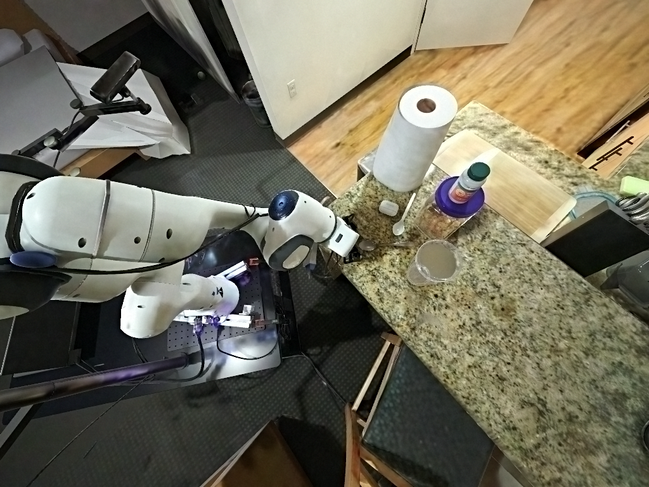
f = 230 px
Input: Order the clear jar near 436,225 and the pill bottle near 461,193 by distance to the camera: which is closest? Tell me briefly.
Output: The pill bottle is nearer.
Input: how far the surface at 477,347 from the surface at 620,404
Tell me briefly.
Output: ~0.325m
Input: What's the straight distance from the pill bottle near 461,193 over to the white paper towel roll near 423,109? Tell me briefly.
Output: approx 0.236m
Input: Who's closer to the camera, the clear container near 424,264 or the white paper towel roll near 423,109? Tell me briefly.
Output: The white paper towel roll is closest.
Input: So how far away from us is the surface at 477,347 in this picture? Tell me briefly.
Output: Its depth is about 0.630m.
